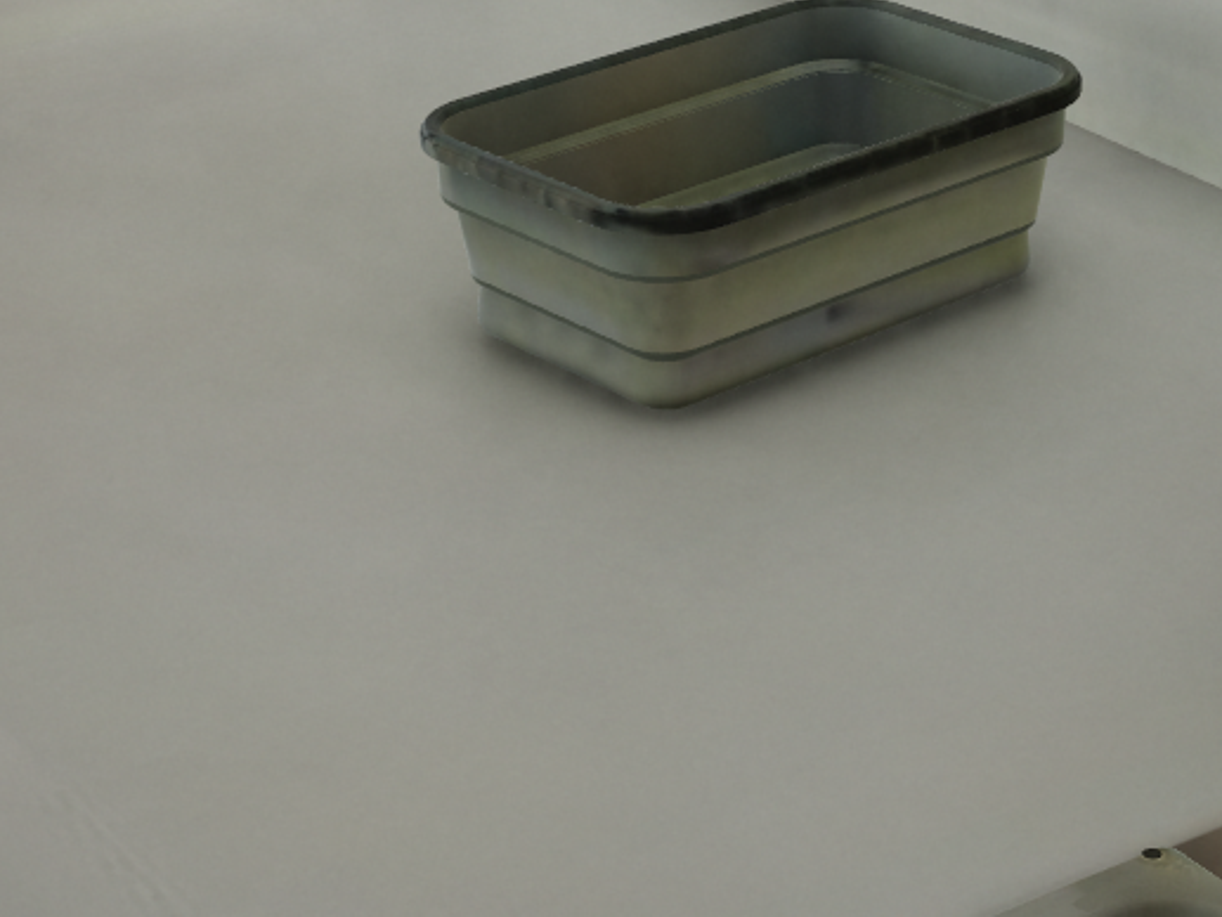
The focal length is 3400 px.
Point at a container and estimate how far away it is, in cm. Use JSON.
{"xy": [802, 211], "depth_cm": 87.7}
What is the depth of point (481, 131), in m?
0.930
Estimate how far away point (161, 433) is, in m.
0.872
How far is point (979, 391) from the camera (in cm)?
89.2
